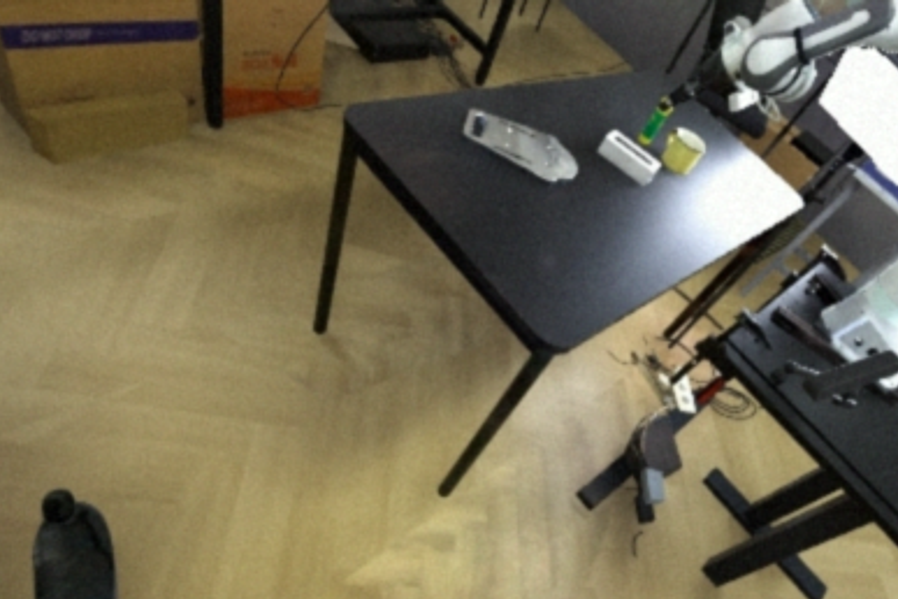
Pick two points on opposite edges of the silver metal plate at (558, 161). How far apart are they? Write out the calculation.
True size ≈ 27.5 cm
Edges: (466, 120), (575, 174)
Size in the image = √((575 - 466)² + (174 - 120)²) = 122 px
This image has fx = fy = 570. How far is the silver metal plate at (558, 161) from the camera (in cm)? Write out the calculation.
Distance = focal length · true size / size in the image = 570 · 27.5 / 122 = 128.5 cm
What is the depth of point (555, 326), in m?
1.068
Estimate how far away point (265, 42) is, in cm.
192.3
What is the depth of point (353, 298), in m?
1.842
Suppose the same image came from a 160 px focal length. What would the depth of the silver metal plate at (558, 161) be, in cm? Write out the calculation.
Distance = focal length · true size / size in the image = 160 · 27.5 / 122 = 36.1 cm
